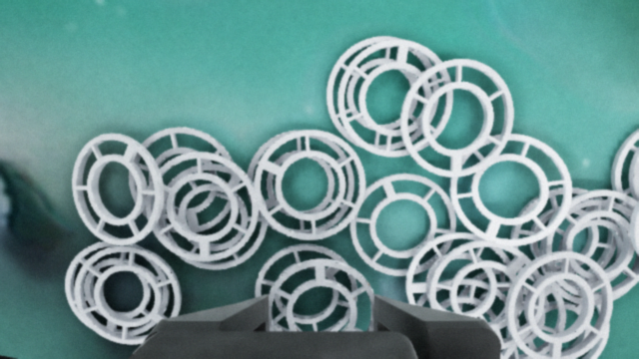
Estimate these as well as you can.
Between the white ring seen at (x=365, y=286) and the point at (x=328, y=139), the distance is 7.0 cm.
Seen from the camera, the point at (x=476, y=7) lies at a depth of 16.8 cm.
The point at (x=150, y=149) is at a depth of 17.9 cm.
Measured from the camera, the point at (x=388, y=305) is 13.8 cm away.
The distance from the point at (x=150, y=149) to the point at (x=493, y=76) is 16.4 cm.
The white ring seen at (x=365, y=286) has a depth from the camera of 16.7 cm.
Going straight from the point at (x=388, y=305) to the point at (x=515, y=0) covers 14.8 cm.
